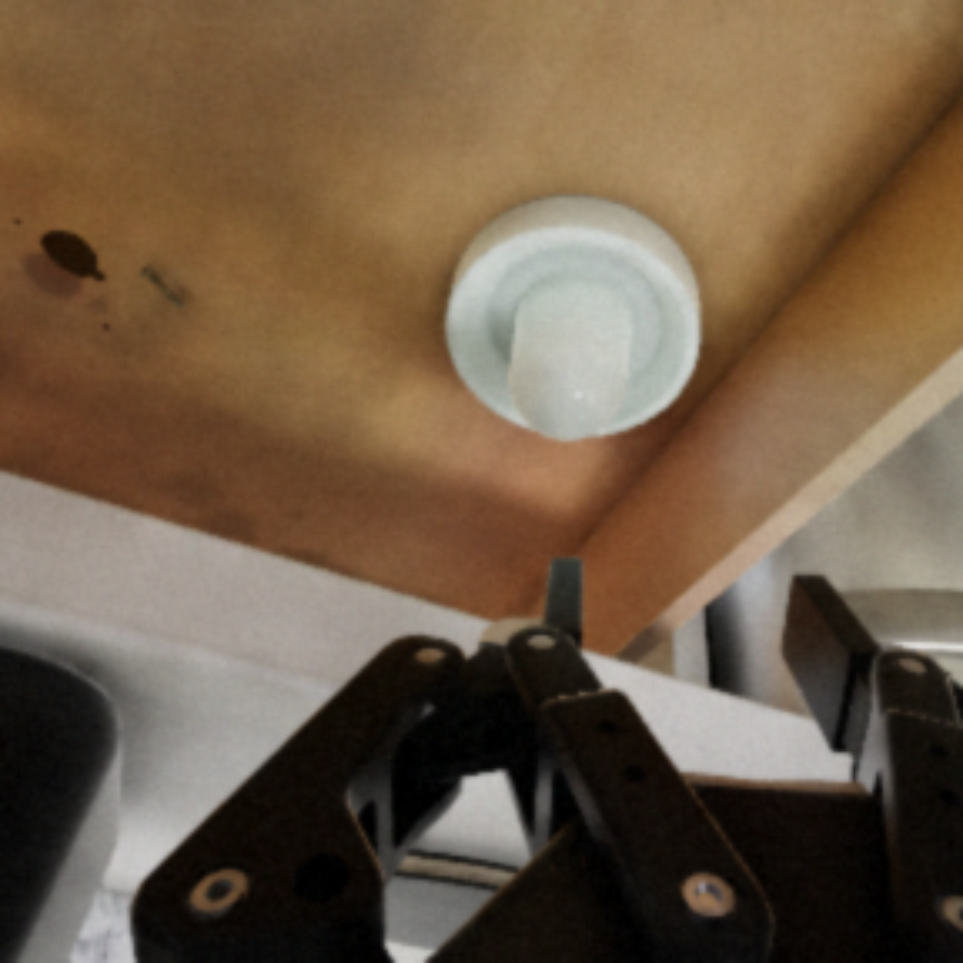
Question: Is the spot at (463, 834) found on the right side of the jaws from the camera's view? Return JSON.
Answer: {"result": false}

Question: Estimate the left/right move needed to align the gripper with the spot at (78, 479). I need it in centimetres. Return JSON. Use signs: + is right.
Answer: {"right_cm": -30.6}

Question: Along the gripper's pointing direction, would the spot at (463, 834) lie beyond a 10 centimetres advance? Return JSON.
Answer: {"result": false}

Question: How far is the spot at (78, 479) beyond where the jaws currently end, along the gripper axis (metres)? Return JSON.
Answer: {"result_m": 0.216}

